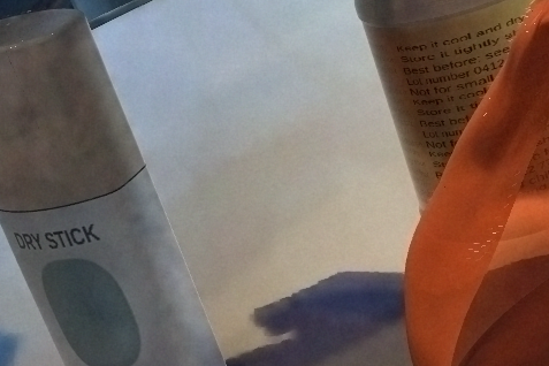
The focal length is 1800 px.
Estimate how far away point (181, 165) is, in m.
0.713
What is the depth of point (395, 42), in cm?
46.6
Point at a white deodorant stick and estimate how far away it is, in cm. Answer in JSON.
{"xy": [96, 282], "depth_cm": 48.8}
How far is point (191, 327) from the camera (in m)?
0.500
